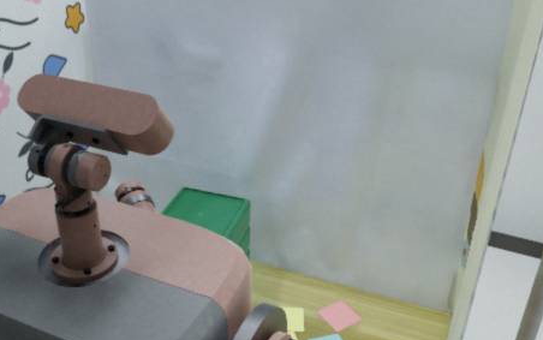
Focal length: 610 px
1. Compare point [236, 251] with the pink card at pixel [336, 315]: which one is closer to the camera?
point [236, 251]
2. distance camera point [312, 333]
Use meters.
roughly 1.400 m
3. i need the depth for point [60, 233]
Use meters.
roughly 0.572 m
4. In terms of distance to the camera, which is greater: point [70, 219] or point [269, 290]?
point [269, 290]
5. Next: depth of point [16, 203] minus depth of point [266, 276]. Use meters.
roughly -0.879 m
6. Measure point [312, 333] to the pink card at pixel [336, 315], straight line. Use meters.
roughly 0.083 m
